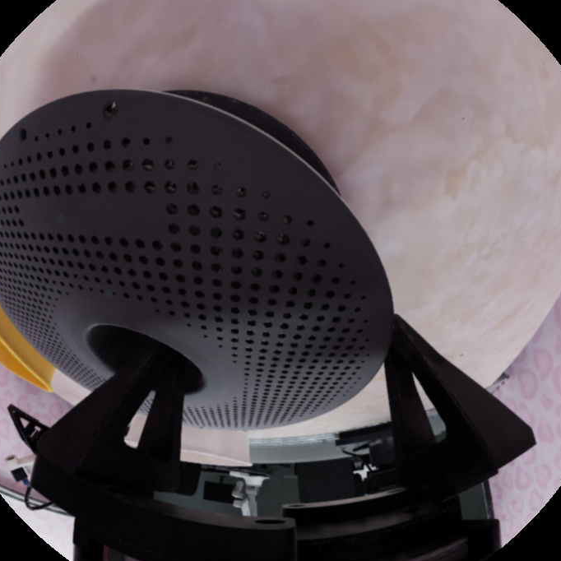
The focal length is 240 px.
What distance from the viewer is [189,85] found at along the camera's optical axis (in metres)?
0.074

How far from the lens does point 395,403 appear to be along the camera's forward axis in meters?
0.087

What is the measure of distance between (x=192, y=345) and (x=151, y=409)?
4.6 cm

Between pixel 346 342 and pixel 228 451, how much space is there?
0.357 m

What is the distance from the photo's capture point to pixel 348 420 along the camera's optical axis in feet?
1.180

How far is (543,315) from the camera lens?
7.63 inches

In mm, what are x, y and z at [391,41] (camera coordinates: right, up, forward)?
(47, 99, 58)

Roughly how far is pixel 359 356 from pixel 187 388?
0.082 meters

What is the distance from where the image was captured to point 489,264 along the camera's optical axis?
0.137 meters

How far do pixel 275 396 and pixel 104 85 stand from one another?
6.57 inches

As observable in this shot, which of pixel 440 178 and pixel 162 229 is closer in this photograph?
pixel 162 229

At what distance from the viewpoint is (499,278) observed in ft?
0.480

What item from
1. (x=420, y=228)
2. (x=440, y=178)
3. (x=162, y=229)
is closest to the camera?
(x=162, y=229)

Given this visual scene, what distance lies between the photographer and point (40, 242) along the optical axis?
0.046 metres

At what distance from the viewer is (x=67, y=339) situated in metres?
0.080

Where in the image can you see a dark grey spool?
(311, 348)

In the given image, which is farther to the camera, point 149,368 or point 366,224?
point 366,224

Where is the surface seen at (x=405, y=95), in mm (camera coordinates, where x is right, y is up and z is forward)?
(55, 81, 74)
